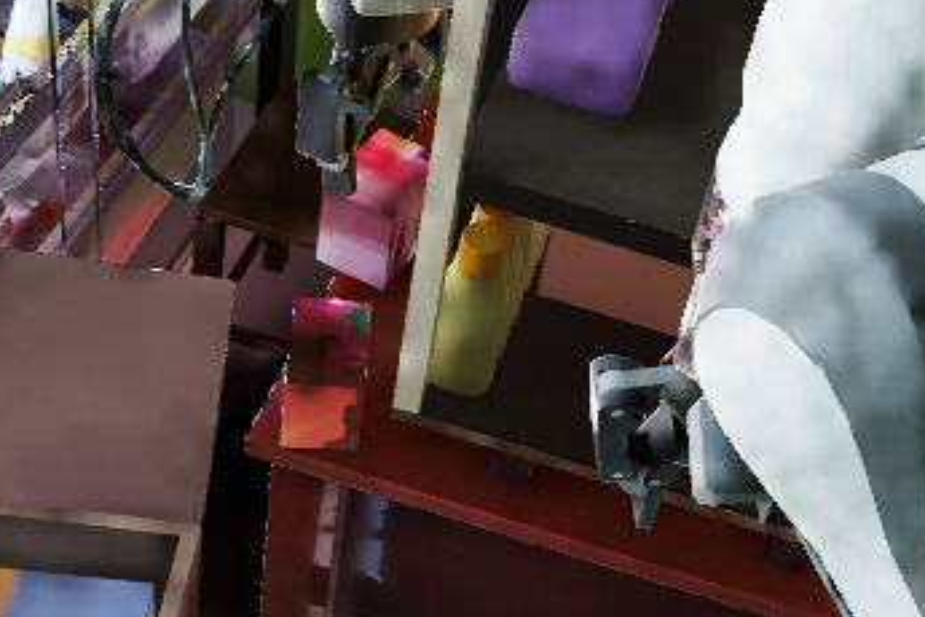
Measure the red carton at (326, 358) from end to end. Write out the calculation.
True size: about 9.0 cm
Endpoints: (319, 447), (332, 300)
Apparent size = sqrt((332 - 319)^2 + (447 - 300)^2) = 148 px
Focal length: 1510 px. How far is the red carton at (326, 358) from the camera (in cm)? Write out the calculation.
Distance from the camera = focal length * true size / apparent size = 1510 * 9.0 / 148 = 91.8 cm
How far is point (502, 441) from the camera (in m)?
0.918
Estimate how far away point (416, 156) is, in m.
1.052
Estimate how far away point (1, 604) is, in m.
1.202
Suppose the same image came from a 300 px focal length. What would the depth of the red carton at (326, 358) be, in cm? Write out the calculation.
Distance from the camera = focal length * true size / apparent size = 300 * 9.0 / 148 = 18.2 cm
